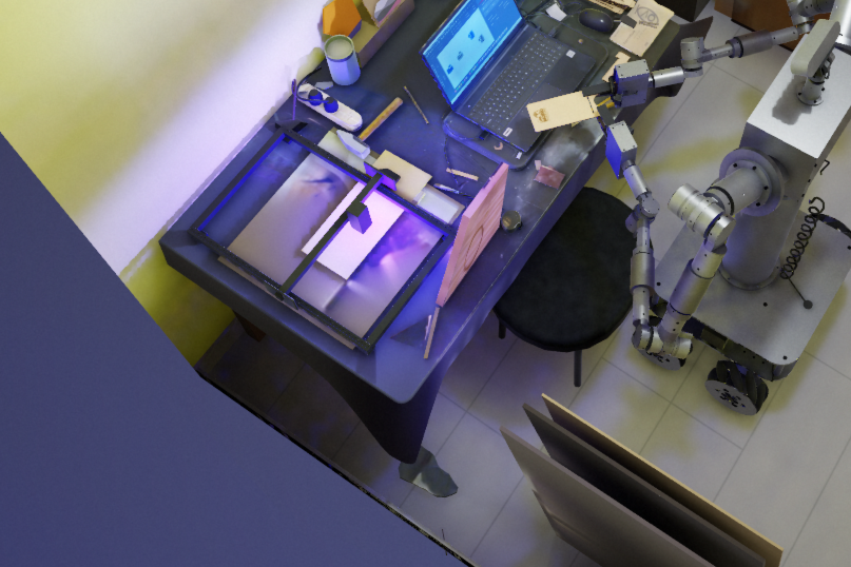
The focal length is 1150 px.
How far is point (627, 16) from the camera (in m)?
3.315
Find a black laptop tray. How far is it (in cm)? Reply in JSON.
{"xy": [465, 128], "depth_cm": 314.0}
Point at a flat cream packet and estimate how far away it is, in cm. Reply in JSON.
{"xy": [646, 6], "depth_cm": 333.1}
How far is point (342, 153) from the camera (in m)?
3.116
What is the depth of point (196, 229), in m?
2.978
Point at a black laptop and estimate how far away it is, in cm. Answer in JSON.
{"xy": [482, 27], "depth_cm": 315.4}
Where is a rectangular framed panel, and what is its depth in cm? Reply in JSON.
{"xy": [353, 309], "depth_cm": 290.5}
